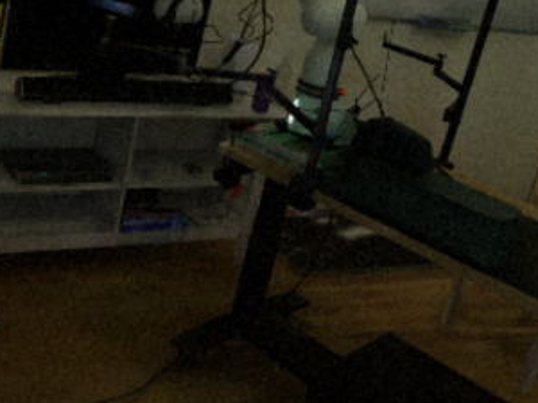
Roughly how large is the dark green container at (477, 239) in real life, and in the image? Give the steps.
Physical size ≈ 42.3 cm
Edges: (342, 169), (511, 242)
Size in the image = √((511 - 342)² + (242 - 169)²) = 184 px
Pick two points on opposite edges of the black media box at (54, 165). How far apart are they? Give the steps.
Physical size ≈ 37.7 cm
Edges: (3, 165), (110, 165)
Size in the image = 110 - 3 = 107 px
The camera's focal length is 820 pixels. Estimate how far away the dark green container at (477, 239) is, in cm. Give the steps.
Depth = focal length × physical size / size in the image = 820 × 42.3 / 184 = 188.5 cm
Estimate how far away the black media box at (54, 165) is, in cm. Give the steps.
Depth = focal length × physical size / size in the image = 820 × 37.7 / 107 = 288.9 cm
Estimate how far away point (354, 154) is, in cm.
205.8
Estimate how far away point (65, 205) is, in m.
3.111
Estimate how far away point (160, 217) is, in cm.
306.1
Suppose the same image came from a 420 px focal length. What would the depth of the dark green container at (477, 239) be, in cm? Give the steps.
Depth = focal length × physical size / size in the image = 420 × 42.3 / 184 = 96.6 cm
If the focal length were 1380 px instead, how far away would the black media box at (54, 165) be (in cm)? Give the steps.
Depth = focal length × physical size / size in the image = 1380 × 37.7 / 107 = 486.2 cm
